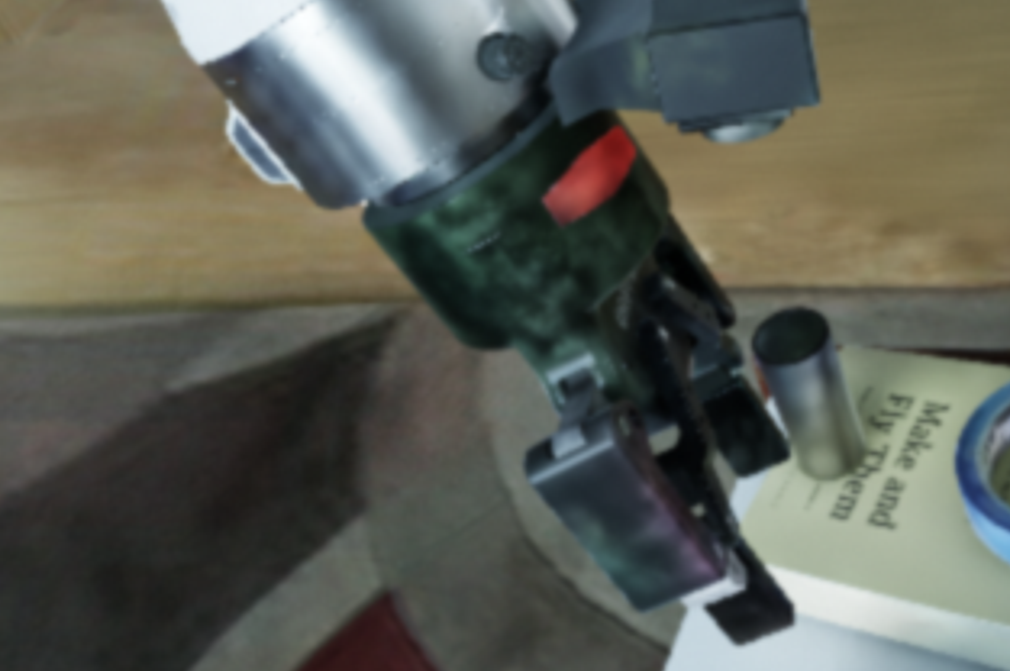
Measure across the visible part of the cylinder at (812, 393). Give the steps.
Actual size ≈ 3.3 cm
Edges: (774, 407), (847, 382)
Apparent size = √((847 − 774)² + (407 − 382)²) = 77 px
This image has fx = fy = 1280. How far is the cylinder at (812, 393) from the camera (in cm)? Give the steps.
Depth = focal length × actual size / apparent size = 1280 × 3.3 / 77 = 54.9 cm
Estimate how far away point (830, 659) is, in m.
0.55
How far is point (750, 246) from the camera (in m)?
1.46
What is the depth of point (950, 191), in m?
1.42
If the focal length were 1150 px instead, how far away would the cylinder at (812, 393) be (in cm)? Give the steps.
Depth = focal length × actual size / apparent size = 1150 × 3.3 / 77 = 49.3 cm
